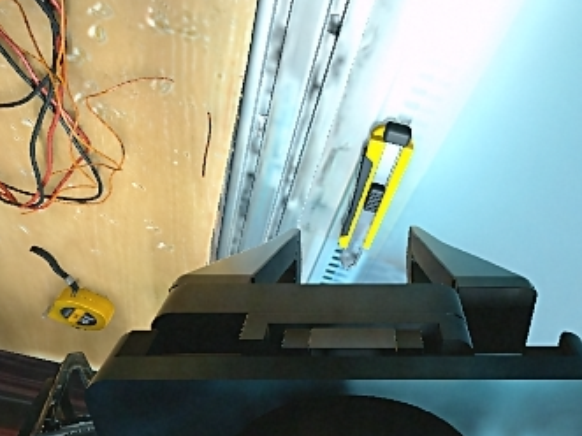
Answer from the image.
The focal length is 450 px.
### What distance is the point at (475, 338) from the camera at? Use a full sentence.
The point at (475, 338) is at a depth of 11.3 cm.

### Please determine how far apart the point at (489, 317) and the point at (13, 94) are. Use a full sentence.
From the point at (489, 317) to the point at (13, 94) it is 36.6 cm.

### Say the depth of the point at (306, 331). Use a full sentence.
The estimated depth of the point at (306, 331) from the camera is 9.9 cm.

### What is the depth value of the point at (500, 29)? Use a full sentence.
Looking through the camera, the point at (500, 29) is about 22.9 cm away.

